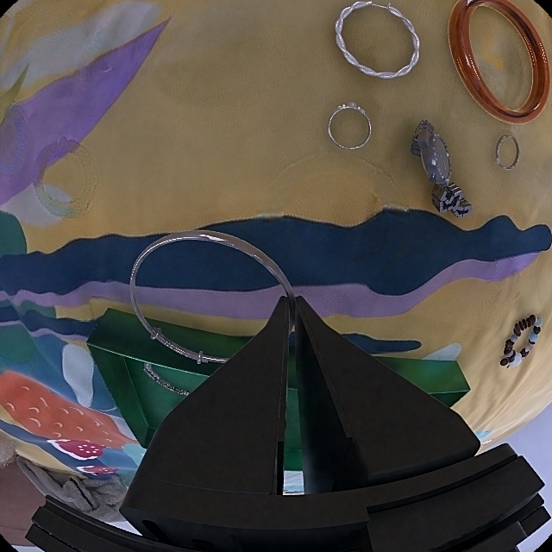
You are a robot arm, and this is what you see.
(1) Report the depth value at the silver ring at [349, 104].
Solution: About 89 mm.
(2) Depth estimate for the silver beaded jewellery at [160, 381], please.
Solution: About 197 mm.
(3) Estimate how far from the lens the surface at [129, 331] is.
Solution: About 146 mm.
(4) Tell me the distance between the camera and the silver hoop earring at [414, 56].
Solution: About 73 mm.
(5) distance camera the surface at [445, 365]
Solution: About 186 mm.
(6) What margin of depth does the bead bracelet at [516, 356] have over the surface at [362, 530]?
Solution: About 171 mm.
